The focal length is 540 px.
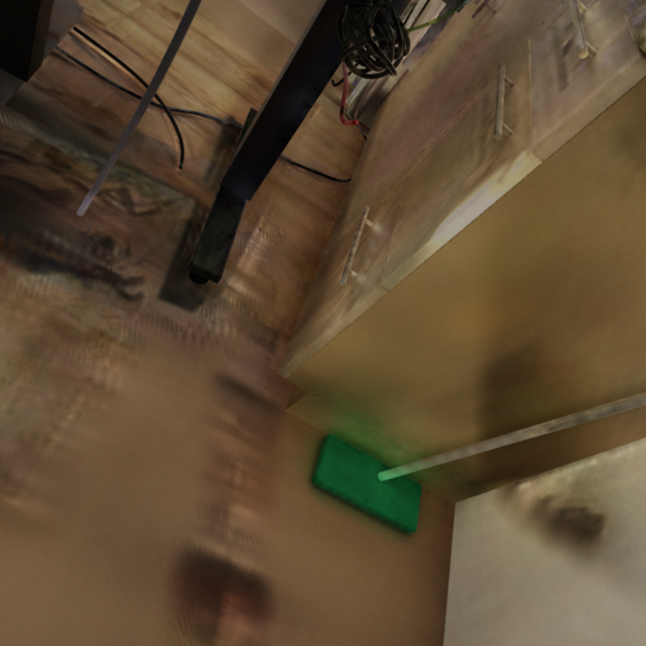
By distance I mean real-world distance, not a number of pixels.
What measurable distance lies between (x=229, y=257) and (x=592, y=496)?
89.3cm

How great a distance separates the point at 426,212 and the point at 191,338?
55.6cm

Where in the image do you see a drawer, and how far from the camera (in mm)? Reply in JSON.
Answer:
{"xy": [359, 268], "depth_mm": 967}

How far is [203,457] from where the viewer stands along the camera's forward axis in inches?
39.53

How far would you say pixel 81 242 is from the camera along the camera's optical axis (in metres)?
1.090

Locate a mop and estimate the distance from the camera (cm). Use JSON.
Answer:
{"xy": [351, 472], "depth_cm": 112.7}

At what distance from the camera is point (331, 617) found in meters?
0.984

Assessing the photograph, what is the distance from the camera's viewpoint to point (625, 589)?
827 mm

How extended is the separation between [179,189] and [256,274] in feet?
0.903

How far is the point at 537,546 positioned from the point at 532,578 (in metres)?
0.058

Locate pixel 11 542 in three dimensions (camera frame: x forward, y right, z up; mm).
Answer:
(789, -452, -319)

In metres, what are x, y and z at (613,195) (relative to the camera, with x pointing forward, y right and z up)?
(0.633, 0.338, 0.148)

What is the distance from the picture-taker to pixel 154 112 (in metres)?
1.380

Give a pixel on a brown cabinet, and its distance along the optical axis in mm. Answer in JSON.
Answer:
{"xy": [514, 21], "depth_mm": 972}

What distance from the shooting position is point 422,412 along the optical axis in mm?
1034

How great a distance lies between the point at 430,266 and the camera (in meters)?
0.773

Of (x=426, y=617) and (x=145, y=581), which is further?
(x=426, y=617)

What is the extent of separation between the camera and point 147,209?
1.217 metres

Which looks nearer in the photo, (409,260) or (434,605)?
(409,260)

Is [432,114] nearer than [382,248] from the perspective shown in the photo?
No
